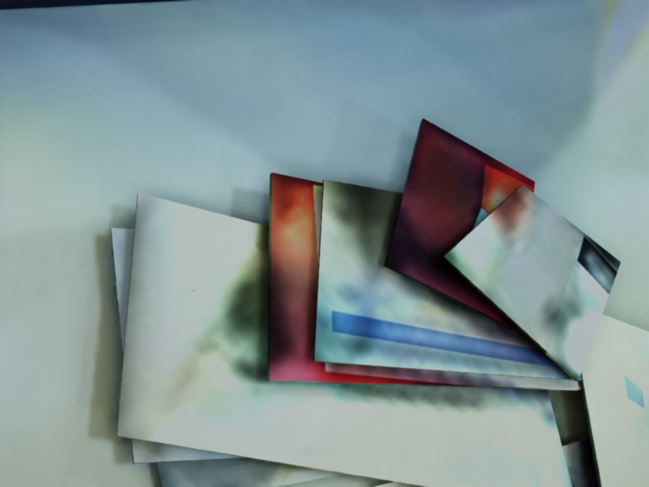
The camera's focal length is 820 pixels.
Using depth, how far is pixel (593, 421) from the small card near (566, 286), in centimeters? 3.4
Using depth, how far is pixel (257, 324) from pixel (292, 318), in centimeters? 0.8
Using depth, how far is pixel (637, 425) from pixel (386, 400), in centimeters? 7.4
Using depth, how far is pixel (350, 84) from pixel (604, 394), in centimeters? 10.7
Is it the case that pixel (386, 400) is closer to the camera than pixel (350, 84)? (yes/no) Yes
Range to the small card near (566, 286), in centimeters? 20.8
